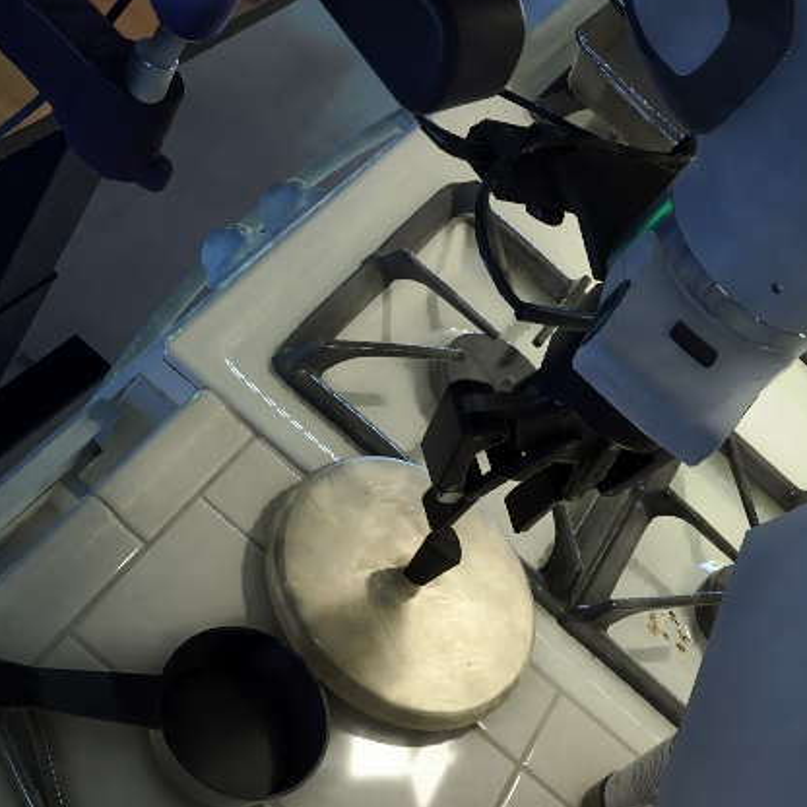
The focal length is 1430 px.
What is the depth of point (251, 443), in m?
0.79
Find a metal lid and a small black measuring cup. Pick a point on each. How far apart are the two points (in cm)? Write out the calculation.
Metal lid: at (383, 652), depth ~ 72.9 cm
Small black measuring cup: at (237, 707), depth ~ 68.7 cm
Gap across the image ~ 6.9 cm
Depth gap = 72.9 - 68.7 = 4.2 cm
Distance = sqrt(gap across the image**2 + depth gap**2) = sqrt(6.9**2 + 4.2**2) = 8.1 cm
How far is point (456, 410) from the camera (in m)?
0.62
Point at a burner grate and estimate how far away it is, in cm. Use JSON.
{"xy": [293, 361], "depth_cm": 83.2}
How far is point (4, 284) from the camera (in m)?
1.31
